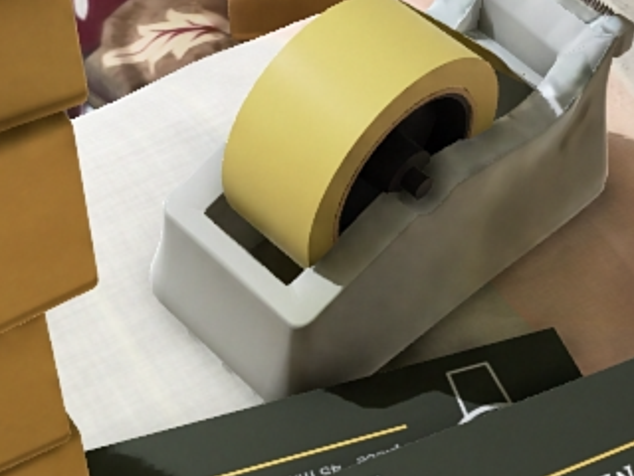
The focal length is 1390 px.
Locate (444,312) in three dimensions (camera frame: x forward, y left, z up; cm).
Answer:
(57.9, -5.3, -3.1)

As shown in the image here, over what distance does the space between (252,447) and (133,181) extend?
16.0cm

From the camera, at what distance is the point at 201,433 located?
51.7 centimetres

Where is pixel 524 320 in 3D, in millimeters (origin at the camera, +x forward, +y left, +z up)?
(582, -86, -34)

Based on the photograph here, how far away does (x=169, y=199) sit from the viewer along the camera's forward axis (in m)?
0.55

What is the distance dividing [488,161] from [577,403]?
0.346 ft

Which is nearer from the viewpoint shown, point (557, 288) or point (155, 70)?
point (557, 288)

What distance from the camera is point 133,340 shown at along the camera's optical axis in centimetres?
57.3

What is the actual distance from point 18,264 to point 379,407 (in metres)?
0.28

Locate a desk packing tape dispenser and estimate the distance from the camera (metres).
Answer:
(563,133), 0.587 metres

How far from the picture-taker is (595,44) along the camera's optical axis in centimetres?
57.1

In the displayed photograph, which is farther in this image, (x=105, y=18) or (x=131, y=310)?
(x=105, y=18)

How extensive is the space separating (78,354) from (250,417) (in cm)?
8.8

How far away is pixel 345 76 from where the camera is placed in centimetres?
49.6

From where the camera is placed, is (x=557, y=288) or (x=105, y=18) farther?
(x=105, y=18)

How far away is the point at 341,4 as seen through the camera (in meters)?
0.52

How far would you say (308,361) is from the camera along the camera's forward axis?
0.53m

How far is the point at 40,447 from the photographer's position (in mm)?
308
